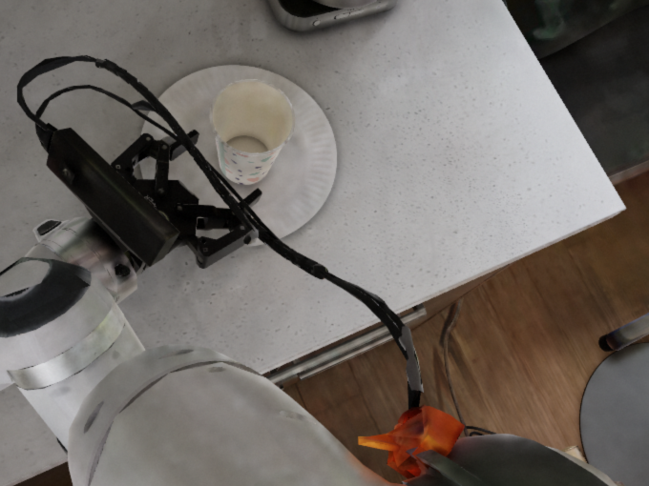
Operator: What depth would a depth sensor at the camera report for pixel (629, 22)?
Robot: 1520 millimeters.
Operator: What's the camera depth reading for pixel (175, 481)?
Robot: 282 millimeters.
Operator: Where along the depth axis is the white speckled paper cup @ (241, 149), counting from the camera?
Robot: 835 millimeters.
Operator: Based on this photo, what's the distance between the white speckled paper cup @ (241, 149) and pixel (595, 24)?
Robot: 927 millimeters.
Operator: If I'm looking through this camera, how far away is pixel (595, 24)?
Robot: 1427 millimeters.
